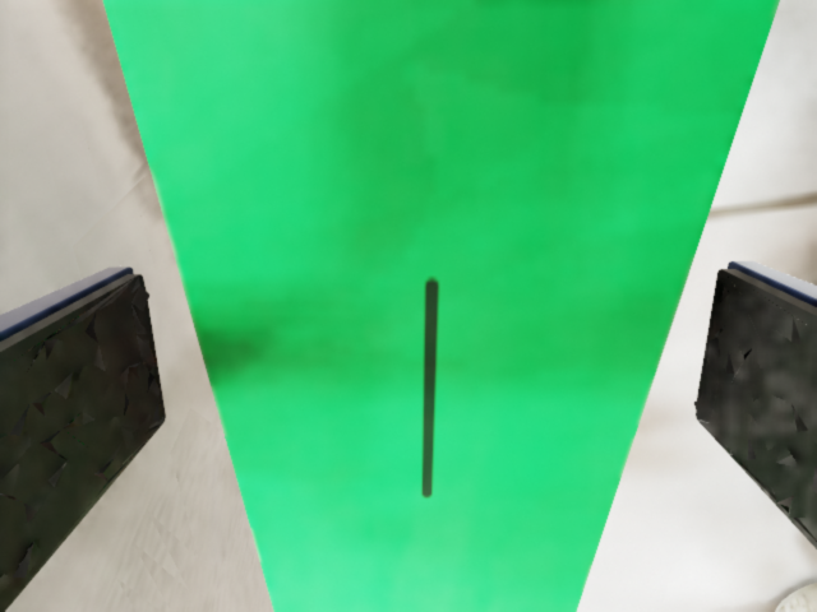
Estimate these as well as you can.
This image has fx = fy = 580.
Lining up with pixel <404, 599> — what's the left/right and up/down move for the gripper? left 0.004m; down 0.056m
Lining up with pixel <508, 598> — what's the left/right and up/down move for the gripper? right 0.016m; down 0.055m
Camera-to-pixel <508, 598> range? 0.113m
How far ahead along the tool axis is pixel <404, 599> from the TCP? 0.005m
